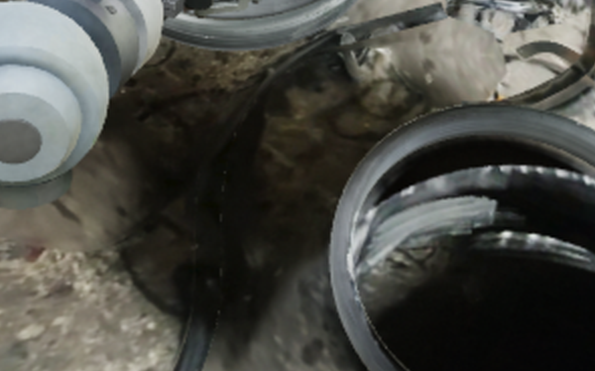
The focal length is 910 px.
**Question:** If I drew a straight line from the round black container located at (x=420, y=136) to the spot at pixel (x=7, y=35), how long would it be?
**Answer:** ~0.355 m

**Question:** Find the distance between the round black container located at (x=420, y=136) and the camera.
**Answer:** Roughly 0.707 m.

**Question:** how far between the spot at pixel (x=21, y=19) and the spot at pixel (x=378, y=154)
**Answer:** Approximately 0.313 m.

